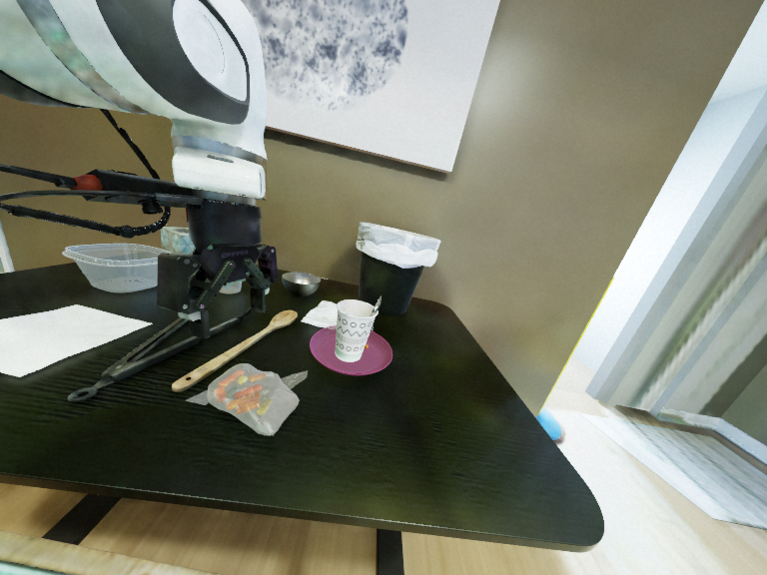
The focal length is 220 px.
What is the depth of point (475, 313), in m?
1.05
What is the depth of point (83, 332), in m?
0.40
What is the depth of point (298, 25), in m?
0.71
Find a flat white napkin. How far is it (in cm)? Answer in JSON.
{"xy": [83, 325], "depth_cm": 41.4}
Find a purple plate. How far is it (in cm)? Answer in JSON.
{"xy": [328, 357], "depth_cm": 47.8}
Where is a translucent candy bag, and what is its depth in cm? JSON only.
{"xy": [242, 394], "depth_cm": 32.4}
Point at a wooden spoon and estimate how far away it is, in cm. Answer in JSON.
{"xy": [195, 376], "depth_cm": 35.6}
